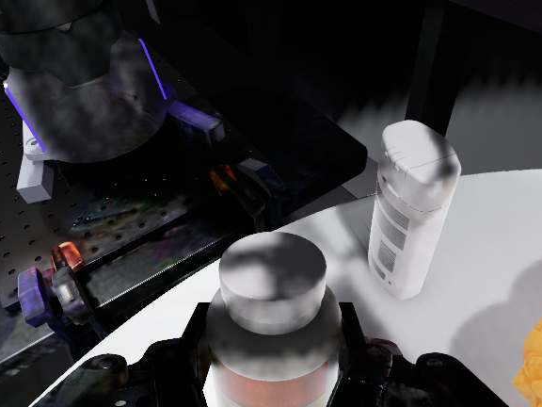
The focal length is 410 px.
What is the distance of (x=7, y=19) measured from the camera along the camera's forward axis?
0.356m

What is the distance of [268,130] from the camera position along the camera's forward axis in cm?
54.9

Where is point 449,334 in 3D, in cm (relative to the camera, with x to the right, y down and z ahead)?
(11.2, 8.3, 25.6)

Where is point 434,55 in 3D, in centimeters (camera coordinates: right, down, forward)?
(44.0, -39.9, 109.5)

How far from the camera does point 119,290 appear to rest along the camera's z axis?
40.4 centimetres

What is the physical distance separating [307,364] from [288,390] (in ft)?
0.043

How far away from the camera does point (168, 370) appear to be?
12.6 cm

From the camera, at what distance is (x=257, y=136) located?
0.543 meters

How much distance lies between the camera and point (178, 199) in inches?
18.15

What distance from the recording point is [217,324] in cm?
15.3

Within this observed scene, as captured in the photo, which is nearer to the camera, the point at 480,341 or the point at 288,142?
the point at 480,341

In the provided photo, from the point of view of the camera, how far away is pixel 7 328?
38.8 centimetres

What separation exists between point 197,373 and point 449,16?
3.741 feet

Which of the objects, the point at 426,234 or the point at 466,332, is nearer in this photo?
the point at 426,234

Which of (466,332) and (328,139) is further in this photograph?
(328,139)

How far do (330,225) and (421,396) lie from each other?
0.658 ft

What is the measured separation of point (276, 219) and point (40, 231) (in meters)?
0.251

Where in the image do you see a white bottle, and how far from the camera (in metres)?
(393, 240), 0.235 metres
